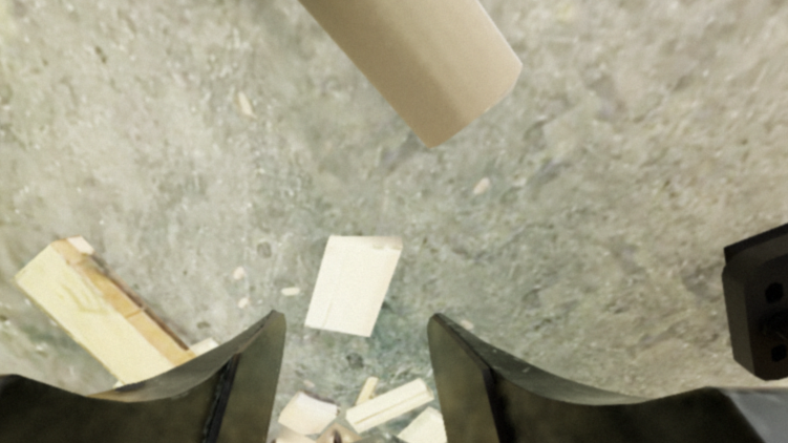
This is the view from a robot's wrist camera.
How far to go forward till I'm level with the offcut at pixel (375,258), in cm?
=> 2.2
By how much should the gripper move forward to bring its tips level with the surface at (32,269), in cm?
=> 2.6
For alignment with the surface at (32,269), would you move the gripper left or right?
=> left
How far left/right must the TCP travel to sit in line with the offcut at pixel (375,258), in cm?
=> right 0.9
